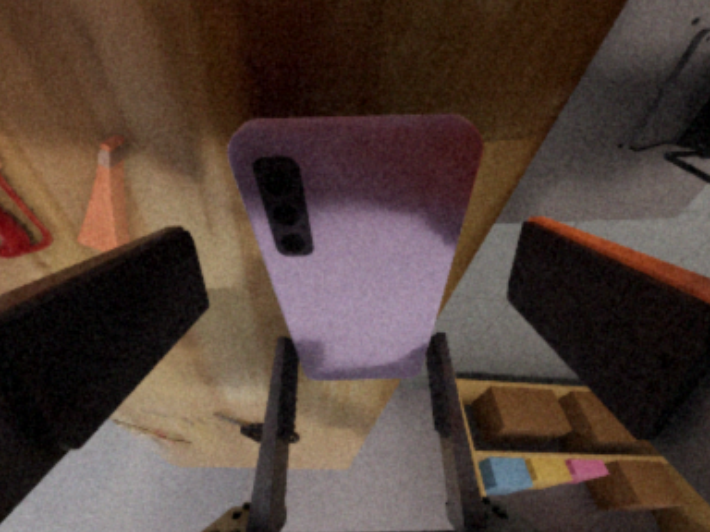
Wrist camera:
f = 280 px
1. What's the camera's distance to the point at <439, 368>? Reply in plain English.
As far as I can tell, the point at <439, 368> is 0.133 m from the camera.
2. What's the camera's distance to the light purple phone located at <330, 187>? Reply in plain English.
The camera depth at the light purple phone located at <330, 187> is 0.082 m.
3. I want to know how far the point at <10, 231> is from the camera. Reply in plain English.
Relative to the camera, the point at <10, 231> sits at a depth of 0.168 m.
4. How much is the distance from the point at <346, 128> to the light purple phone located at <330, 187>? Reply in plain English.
The Euclidean distance from the point at <346, 128> to the light purple phone located at <330, 187> measures 0.017 m.
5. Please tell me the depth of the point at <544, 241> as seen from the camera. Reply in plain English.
The z-distance from the camera to the point at <544, 241> is 0.063 m.
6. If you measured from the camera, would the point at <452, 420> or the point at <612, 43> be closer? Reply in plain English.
In the depth comparison of the point at <452, 420> and the point at <612, 43>, the closer one is the point at <452, 420>.
